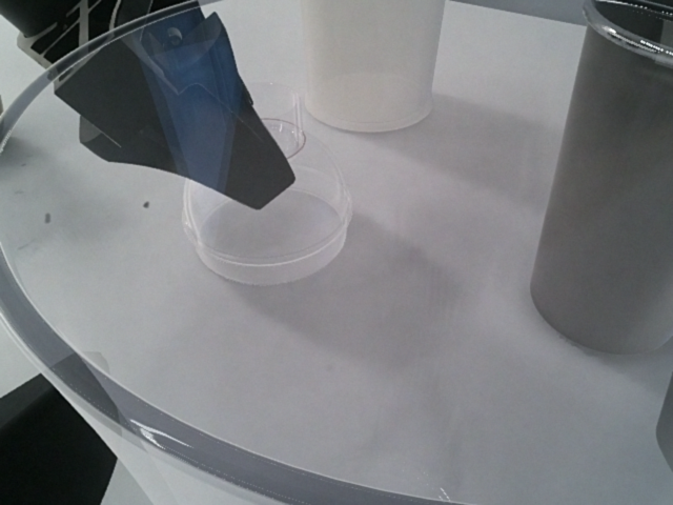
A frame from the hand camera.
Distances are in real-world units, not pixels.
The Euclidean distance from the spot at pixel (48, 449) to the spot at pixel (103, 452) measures 1.7 cm.
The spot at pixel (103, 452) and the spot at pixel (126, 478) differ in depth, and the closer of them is the spot at pixel (103, 452).
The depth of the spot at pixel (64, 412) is 7.4 cm.
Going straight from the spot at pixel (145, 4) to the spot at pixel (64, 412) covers 10.7 cm.
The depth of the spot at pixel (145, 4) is 13.2 cm.
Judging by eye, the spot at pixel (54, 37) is 15.2 cm from the camera.
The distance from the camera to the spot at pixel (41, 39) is 15.3 cm.
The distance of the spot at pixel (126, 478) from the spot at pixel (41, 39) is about 14.6 cm.
